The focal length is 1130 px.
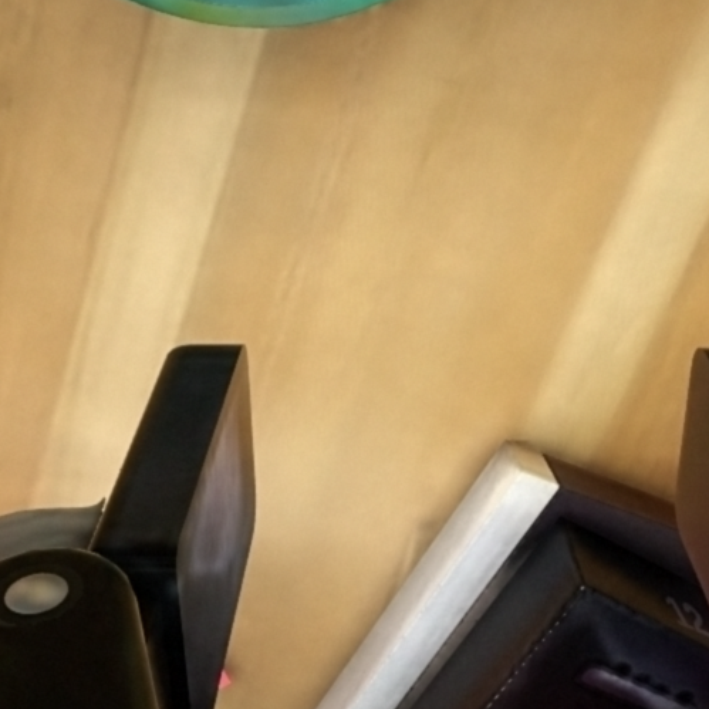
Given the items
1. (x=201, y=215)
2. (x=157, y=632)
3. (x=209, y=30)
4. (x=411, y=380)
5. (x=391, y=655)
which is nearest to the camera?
(x=157, y=632)

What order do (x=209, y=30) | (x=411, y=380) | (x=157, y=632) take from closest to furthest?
(x=157, y=632) → (x=209, y=30) → (x=411, y=380)

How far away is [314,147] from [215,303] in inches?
2.02

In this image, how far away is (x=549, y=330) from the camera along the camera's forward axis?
0.33m

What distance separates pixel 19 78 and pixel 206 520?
0.692 feet

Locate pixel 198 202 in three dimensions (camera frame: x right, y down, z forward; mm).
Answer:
(-40, -39, 296)

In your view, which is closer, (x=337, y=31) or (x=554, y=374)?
(x=337, y=31)

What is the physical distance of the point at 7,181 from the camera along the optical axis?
11.34 inches

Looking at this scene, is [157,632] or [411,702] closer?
[157,632]

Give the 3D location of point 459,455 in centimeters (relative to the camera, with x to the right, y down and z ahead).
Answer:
(3.2, 3.1, 34.3)

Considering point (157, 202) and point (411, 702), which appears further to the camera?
point (411, 702)

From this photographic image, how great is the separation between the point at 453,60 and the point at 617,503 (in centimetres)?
14.1

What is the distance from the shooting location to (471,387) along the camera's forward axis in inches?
13.05

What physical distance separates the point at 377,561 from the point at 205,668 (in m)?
0.27

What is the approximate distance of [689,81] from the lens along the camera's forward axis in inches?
11.58

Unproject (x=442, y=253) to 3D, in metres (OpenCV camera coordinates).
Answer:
(0.024, -0.028, 0.310)

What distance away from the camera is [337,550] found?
35.5 centimetres

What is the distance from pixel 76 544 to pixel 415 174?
0.22 meters

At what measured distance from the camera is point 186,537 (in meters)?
0.09

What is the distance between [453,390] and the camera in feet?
1.09

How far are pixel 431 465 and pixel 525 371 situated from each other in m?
0.04

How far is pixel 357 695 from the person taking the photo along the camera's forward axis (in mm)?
362

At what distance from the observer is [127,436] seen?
12.87 inches
